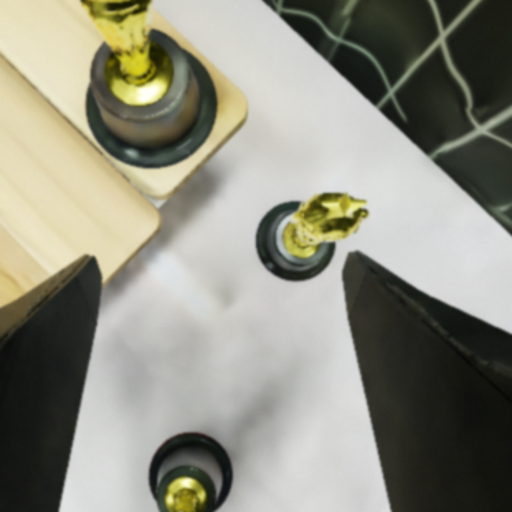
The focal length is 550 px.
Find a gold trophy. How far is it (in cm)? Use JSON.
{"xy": [326, 216], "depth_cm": 21.8}
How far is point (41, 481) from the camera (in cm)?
10.9
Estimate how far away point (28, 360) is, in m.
0.10
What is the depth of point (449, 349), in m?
0.09
